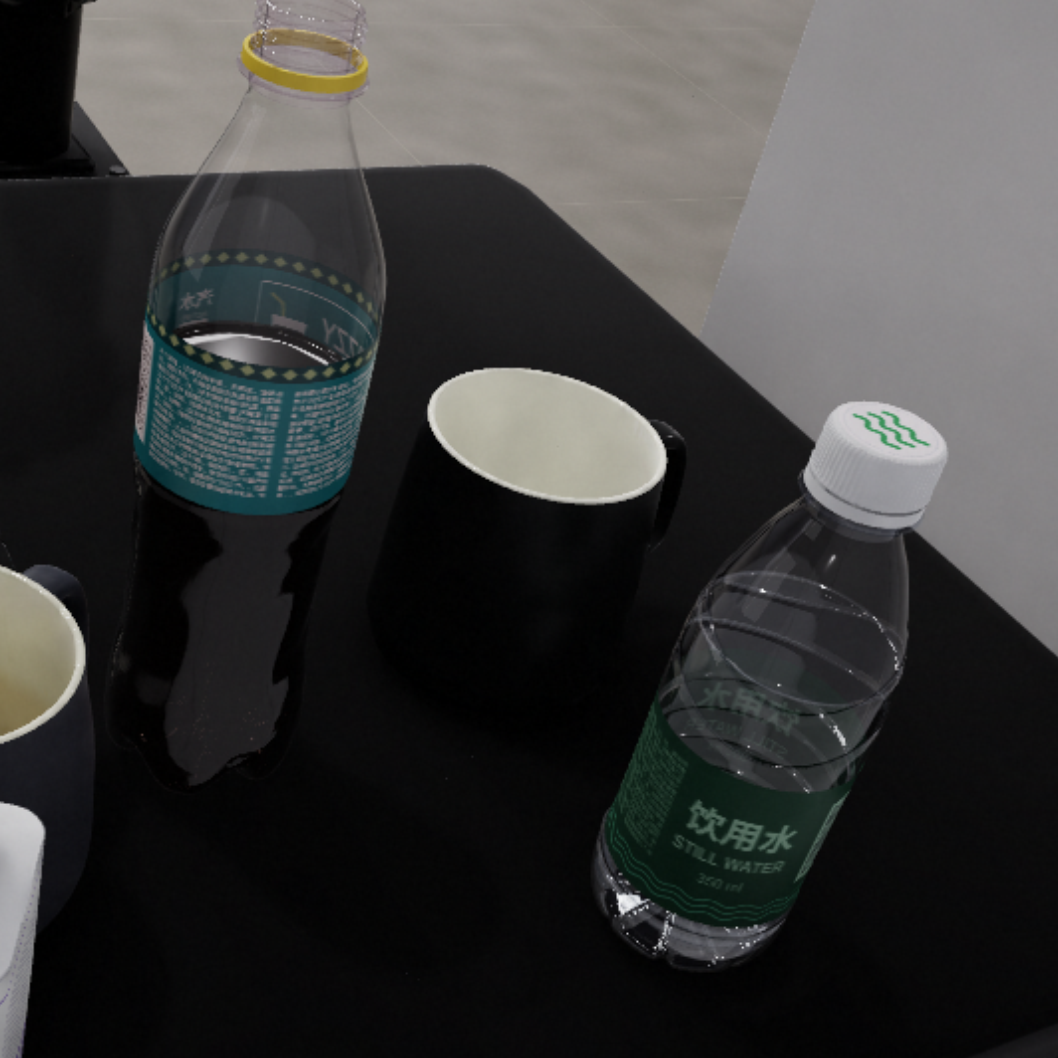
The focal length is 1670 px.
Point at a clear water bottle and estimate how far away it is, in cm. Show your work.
Location: (726, 822)
Opposite edges: (660, 681), (860, 767)
Span in pixels = √((860 - 660)² + (767 - 681)²) = 218 px
True span ≈ 5.8 cm
Distance from the camera = focal length × true span / span in pixels = 1670 × 5.8 / 218 = 44.4 cm
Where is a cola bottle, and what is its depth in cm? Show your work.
Location: (205, 645)
Opposite edges: (139, 375), (363, 405)
Span in pixels = √((363 - 139)² + (405 - 375)²) = 226 px
True span ≈ 6.0 cm
Distance from the camera = focal length × true span / span in pixels = 1670 × 6.0 / 226 = 44.3 cm
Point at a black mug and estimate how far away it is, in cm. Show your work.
Location: (531, 617)
Opposite edges: (466, 709), (576, 379)
Span in pixels = √((576 - 466)² + (709 - 379)²) = 348 px
True span ≈ 12.4 cm
Distance from the camera = focal length × true span / span in pixels = 1670 × 12.4 / 348 = 59.5 cm
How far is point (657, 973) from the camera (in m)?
0.503
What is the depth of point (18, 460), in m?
0.653
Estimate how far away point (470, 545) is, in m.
0.543
